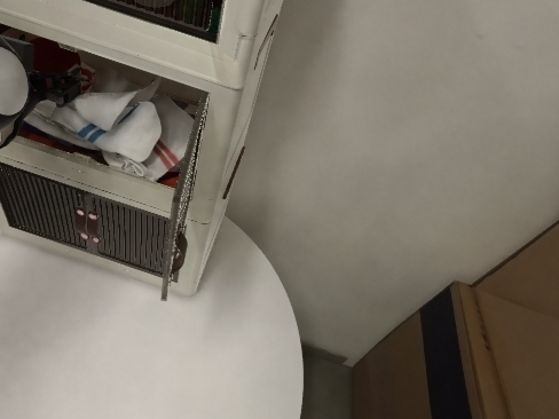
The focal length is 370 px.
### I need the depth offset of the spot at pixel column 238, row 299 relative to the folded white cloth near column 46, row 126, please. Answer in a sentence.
The spot at pixel column 238, row 299 sits 10.4 in further back.

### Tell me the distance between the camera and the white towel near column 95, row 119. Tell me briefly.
Looks like 22.0 in.

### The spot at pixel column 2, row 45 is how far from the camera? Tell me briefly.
It's roughly 13.2 in from the lens.

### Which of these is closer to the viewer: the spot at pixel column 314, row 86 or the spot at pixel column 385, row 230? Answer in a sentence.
The spot at pixel column 314, row 86 is the nearer one.

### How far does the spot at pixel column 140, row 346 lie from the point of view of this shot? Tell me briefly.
Maybe 28.5 in.

